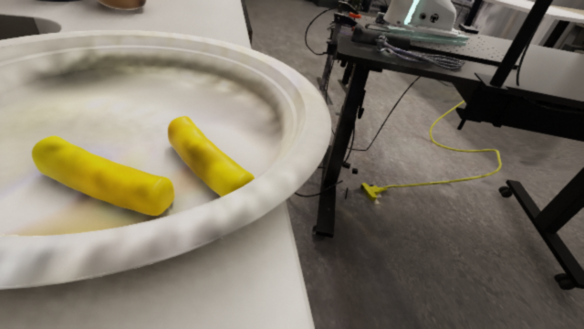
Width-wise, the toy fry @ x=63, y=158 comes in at 0.5 in.
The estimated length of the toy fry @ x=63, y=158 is 2.1 in.
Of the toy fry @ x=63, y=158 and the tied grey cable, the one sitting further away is the tied grey cable.
